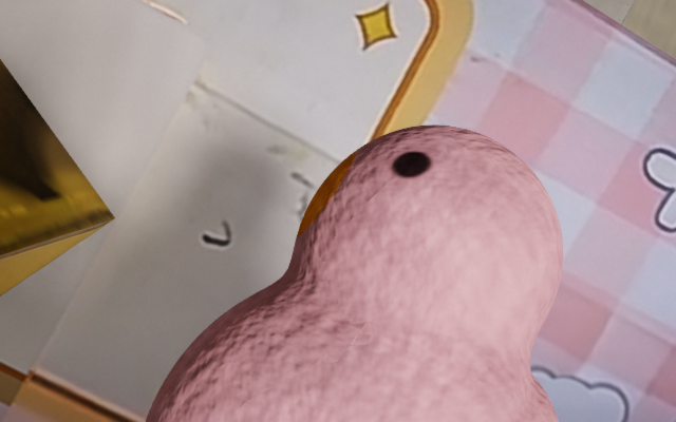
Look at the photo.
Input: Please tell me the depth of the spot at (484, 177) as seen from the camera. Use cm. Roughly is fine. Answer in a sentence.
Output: From the viewpoint of this photo, the spot at (484, 177) is 9 centimeters away.
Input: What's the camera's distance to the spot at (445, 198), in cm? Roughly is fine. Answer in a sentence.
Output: Seen from the camera, the spot at (445, 198) lies at a depth of 9 centimeters.
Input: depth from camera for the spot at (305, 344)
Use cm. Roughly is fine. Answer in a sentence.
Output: The camera is separated from the spot at (305, 344) by 8 centimeters.
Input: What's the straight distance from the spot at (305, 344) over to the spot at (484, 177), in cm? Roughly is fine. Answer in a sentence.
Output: The segment joining the spot at (305, 344) and the spot at (484, 177) has a length of 4 centimeters.
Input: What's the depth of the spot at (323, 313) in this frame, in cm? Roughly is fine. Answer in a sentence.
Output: Measured from the camera, the spot at (323, 313) is 9 centimeters away.
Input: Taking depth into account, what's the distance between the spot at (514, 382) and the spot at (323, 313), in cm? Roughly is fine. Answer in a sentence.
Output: The distance of the spot at (514, 382) from the spot at (323, 313) is about 3 centimeters.
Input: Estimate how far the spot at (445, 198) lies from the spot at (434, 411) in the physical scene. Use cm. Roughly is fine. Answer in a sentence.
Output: Taking depth into account, the spot at (434, 411) and the spot at (445, 198) are 3 centimeters apart.
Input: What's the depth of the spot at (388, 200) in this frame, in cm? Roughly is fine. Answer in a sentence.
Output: From the look of it, the spot at (388, 200) is 9 centimeters from the camera.
